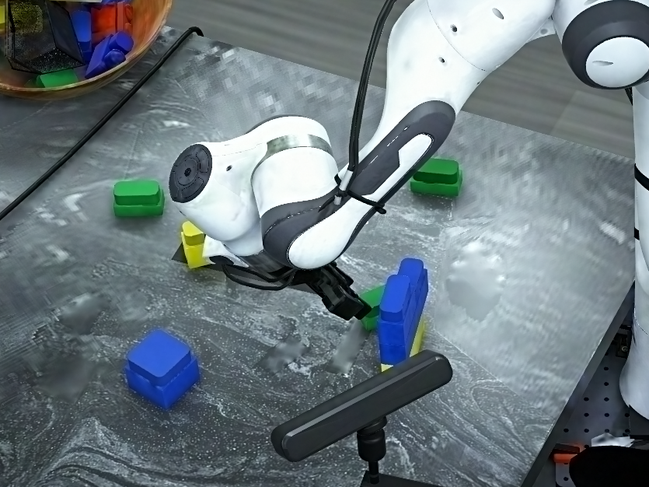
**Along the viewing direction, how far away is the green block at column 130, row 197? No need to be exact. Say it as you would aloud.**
two hundred ninety centimetres

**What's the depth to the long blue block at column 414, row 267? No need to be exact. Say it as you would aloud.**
two hundred sixty-nine centimetres

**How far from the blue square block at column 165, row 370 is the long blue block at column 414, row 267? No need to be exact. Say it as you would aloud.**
thirty-two centimetres

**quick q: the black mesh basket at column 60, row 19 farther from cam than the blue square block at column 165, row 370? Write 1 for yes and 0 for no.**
1

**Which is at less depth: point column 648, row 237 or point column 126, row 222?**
point column 648, row 237

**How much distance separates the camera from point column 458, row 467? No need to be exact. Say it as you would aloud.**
two hundred sixty centimetres

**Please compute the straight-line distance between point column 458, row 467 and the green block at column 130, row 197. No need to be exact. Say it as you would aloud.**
sixty centimetres

